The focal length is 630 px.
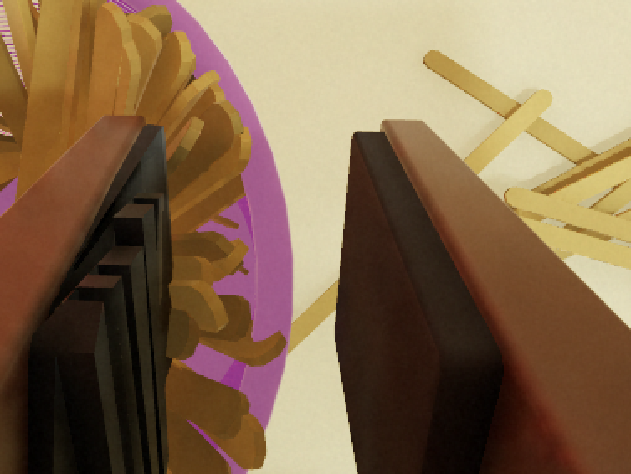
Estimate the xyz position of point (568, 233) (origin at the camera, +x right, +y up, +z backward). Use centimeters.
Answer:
(6.0, 0.1, -15.7)

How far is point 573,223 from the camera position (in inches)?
6.27

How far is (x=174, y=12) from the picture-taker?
0.068 m

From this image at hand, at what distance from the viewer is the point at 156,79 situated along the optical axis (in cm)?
7.0

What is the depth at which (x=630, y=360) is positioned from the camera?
3.1 cm

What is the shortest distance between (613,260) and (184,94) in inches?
5.02

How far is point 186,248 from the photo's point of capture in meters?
0.068

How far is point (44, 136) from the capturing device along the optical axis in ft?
0.298

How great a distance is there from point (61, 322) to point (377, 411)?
0.026 m

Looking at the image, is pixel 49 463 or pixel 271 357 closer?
pixel 49 463

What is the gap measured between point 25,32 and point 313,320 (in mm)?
105

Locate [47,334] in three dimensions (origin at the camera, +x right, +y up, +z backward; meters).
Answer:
(-0.014, -0.005, -0.031)

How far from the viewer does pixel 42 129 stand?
8.9cm

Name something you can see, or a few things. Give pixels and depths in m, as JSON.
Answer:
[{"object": "wooden sticks", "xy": [66, 62], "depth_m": 0.076}, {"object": "loose tan wooden stick", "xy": [595, 185], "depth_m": 0.163}]

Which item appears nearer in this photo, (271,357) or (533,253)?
(533,253)

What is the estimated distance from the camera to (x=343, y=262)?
6.7 centimetres

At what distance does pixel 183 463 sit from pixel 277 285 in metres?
0.021
